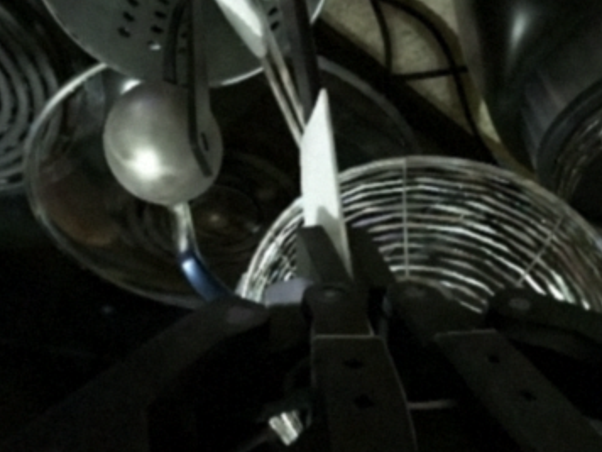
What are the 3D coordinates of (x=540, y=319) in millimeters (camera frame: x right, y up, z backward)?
(43, -17, -120)

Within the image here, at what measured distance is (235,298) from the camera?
0.401 ft

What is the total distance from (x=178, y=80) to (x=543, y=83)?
20.5cm

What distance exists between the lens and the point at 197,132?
0.21m

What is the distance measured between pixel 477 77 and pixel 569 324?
336 millimetres

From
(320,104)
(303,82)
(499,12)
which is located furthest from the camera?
(499,12)

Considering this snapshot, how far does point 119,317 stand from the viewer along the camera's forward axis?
0.64 m

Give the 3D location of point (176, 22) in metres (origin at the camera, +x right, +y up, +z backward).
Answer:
(-0.058, 0.095, -0.288)

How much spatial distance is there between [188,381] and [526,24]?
0.32m

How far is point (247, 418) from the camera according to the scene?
0.392 feet

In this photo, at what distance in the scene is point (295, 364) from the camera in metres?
0.12

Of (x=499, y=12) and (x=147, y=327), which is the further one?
(x=147, y=327)

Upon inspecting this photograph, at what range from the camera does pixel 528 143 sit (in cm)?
38.6

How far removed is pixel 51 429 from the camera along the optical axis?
8.4cm

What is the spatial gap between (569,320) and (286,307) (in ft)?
0.17

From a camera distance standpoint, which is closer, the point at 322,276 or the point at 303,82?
the point at 322,276

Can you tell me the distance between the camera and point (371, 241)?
158mm

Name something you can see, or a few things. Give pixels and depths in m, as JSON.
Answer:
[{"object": "wire mesh strainer", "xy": [591, 232], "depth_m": 0.241}, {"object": "white spatula", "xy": [320, 198], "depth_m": 0.171}, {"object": "black handled utensil", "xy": [198, 70], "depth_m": 0.245}]
